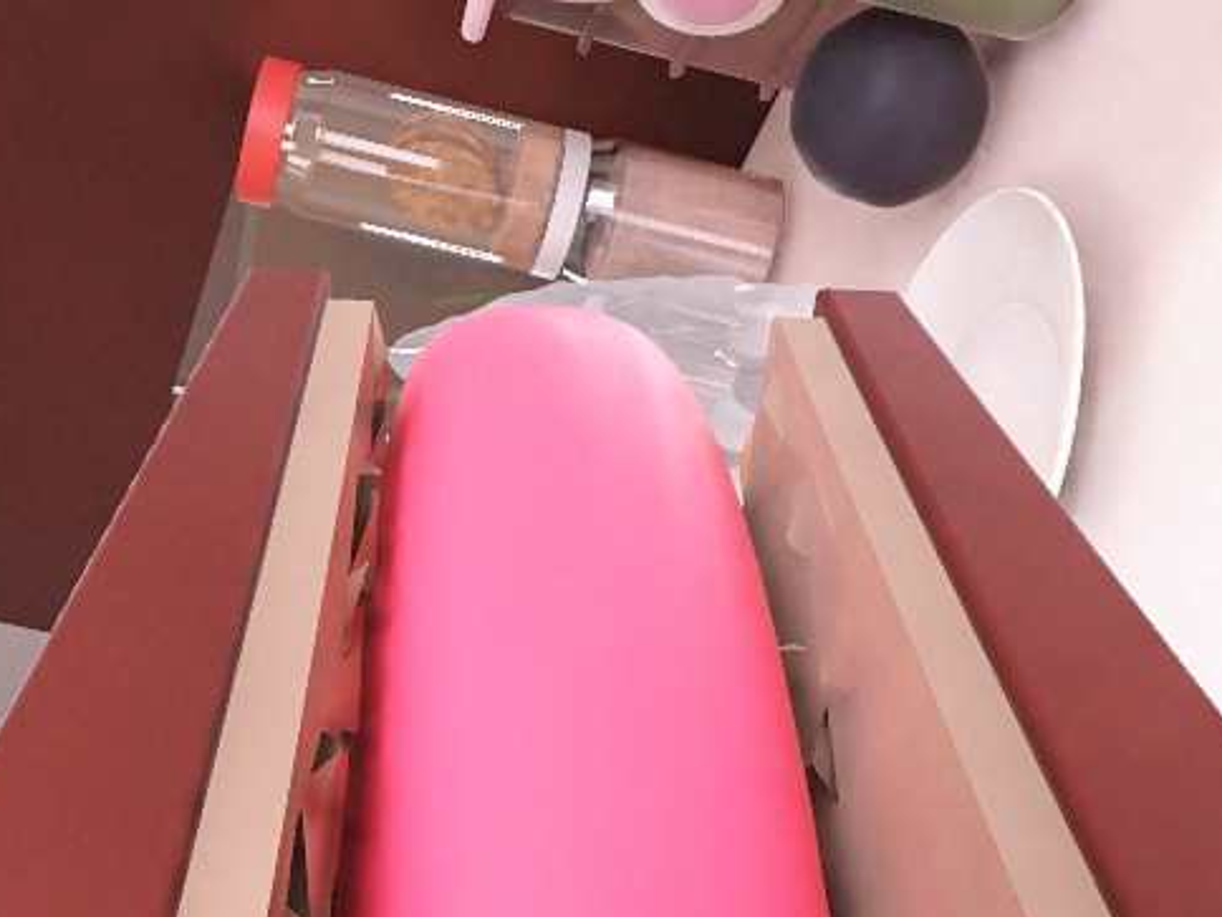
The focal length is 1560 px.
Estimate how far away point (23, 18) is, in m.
1.064
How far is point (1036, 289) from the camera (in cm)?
55.5
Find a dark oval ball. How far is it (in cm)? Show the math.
Pixel: (859, 79)
Opposite edges: (795, 86), (984, 133)
Size in pixels = √((984 - 795)² + (133 - 86)²) = 195 px
Actual size ≈ 8.0 cm
Depth = focal length · actual size / size in pixels = 1560 · 8.0 / 195 = 64.0 cm
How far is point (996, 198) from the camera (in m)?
0.576
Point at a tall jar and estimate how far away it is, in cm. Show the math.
Pixel: (450, 190)
Opposite edges: (283, 135), (552, 202)
Size in pixels = √((552 - 283)² + (202 - 135)²) = 277 px
Actual size ≈ 16.1 cm
Depth = focal length · actual size / size in pixels = 1560 · 16.1 / 277 = 90.7 cm
